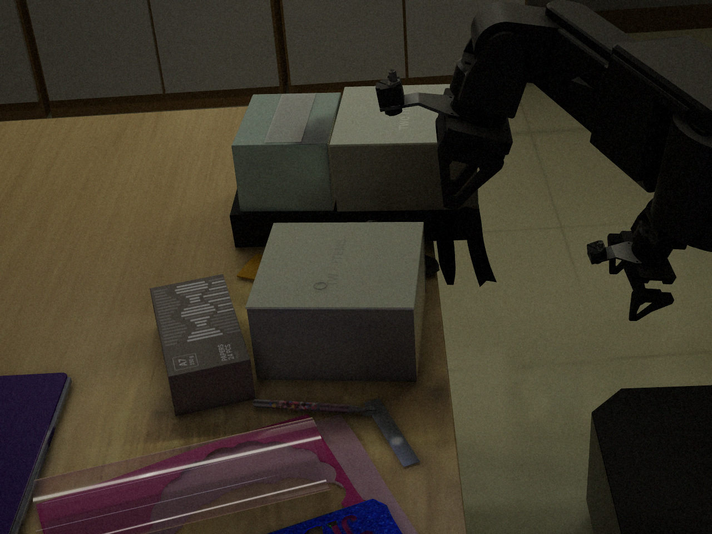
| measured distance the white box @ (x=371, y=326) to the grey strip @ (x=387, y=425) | 11 centimetres |
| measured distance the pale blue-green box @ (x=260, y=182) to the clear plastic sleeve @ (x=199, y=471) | 52 centimetres |
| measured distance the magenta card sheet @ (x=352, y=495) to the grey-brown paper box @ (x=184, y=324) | 31 centimetres |
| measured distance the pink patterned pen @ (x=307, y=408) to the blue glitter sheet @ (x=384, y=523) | 20 centimetres |
